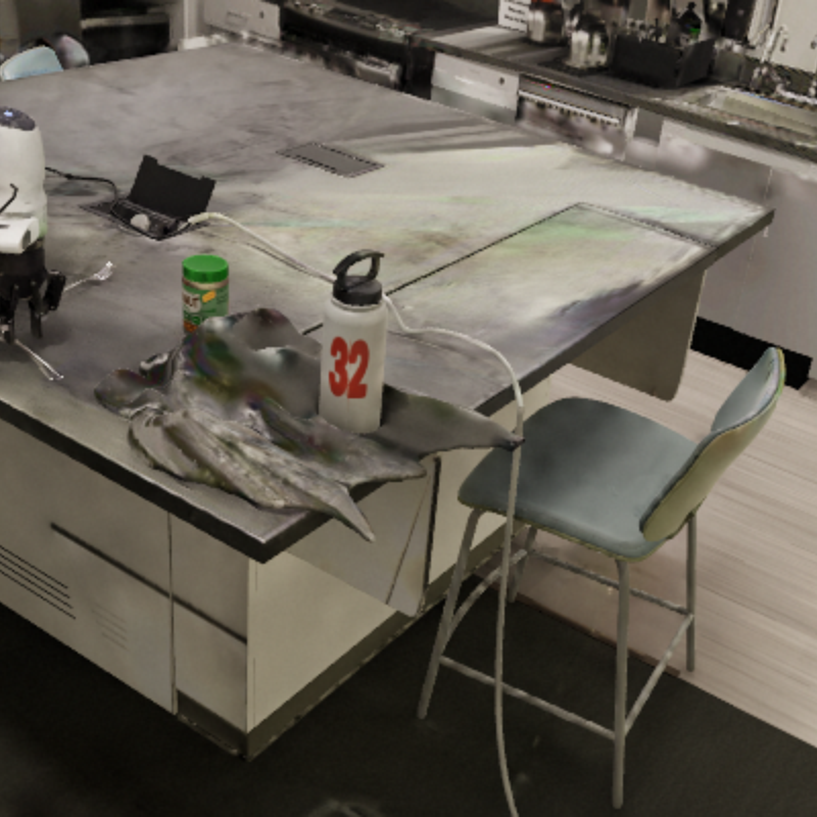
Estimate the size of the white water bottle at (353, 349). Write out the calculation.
Actual size ≈ 27.3 cm
Edges: (350, 433), (358, 251)
Size in the image = sqrt((358 - 350)^2 + (433 - 251)^2) = 182 px
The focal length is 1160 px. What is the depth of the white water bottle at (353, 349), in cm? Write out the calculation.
Depth = focal length * actual size / size in the image = 1160 * 27.3 / 182 = 174.0 cm
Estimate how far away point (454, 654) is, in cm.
274.1
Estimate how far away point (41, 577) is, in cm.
253.2
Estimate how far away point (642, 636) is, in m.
2.885
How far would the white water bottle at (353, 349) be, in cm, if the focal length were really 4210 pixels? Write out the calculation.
Depth = focal length * actual size / size in the image = 4210 * 27.3 / 182 = 631.5 cm
